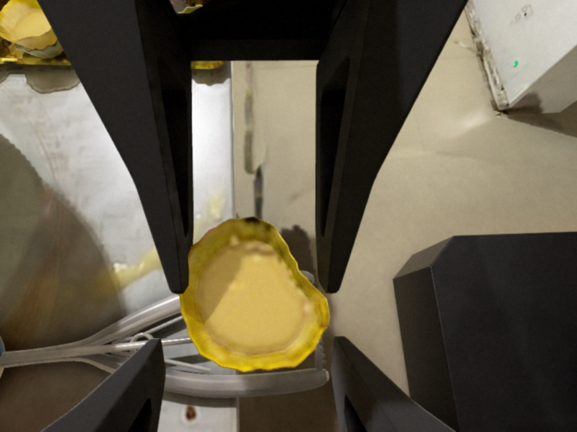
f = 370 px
### how wide the filled baking cup at pixel (x=246, y=281) is? (Unit: m)
0.037 m

### Camera-to-filled baking cup at pixel (x=246, y=281) range? (Unit: m)
0.113 m

